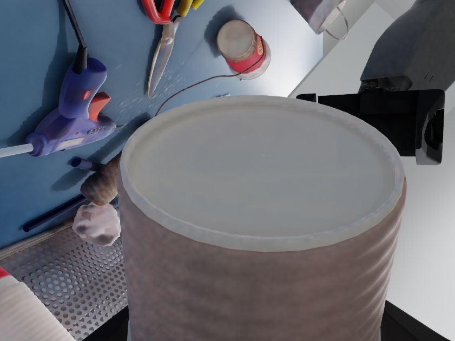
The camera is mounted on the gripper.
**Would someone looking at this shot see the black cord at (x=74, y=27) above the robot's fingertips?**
Yes.

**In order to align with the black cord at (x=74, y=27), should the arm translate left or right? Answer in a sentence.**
For alignment with the black cord at (x=74, y=27), the direction of travel is left.

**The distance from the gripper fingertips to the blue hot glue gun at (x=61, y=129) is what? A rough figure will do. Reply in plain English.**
Straight-line range from the fingertips to the blue hot glue gun at (x=61, y=129): 28 centimetres.

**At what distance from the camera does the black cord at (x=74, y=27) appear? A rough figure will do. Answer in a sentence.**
The estimated depth of the black cord at (x=74, y=27) from the camera is 24 centimetres.

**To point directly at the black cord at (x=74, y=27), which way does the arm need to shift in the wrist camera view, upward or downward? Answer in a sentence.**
Per the wrist feed, pointing the jaws at the black cord at (x=74, y=27) needs a move up.

